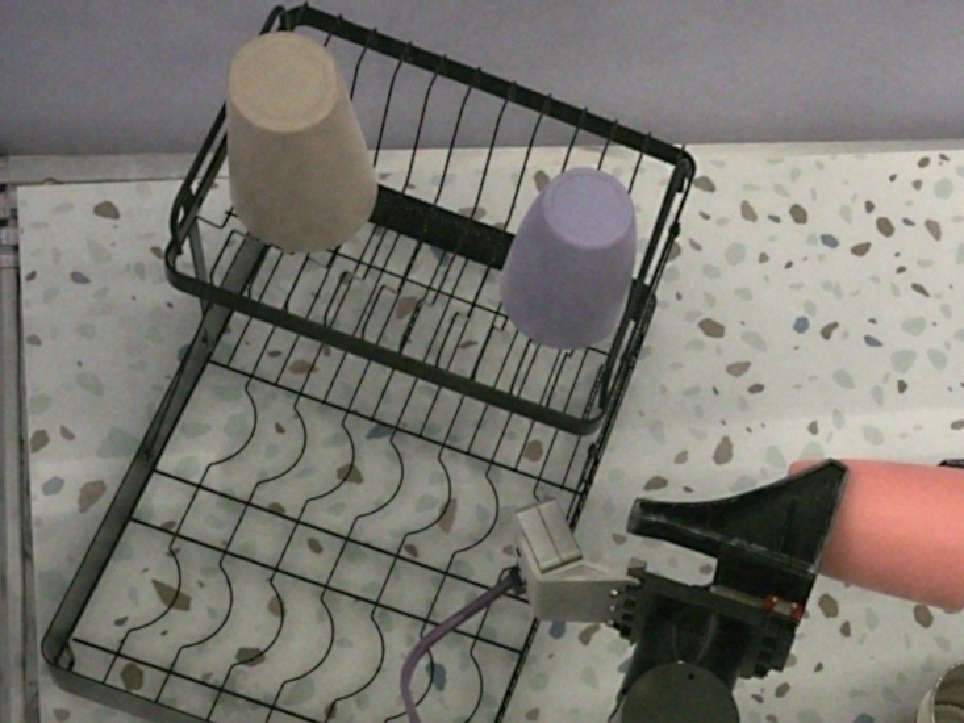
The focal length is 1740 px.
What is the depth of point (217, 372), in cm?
122.9
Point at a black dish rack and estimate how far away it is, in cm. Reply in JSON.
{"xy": [449, 235], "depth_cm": 126.0}
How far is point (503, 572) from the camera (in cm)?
118.7
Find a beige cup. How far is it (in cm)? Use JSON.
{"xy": [295, 120], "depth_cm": 92.9}
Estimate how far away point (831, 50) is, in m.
1.321
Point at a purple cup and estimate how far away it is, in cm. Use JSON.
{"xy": [560, 280], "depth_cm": 99.4}
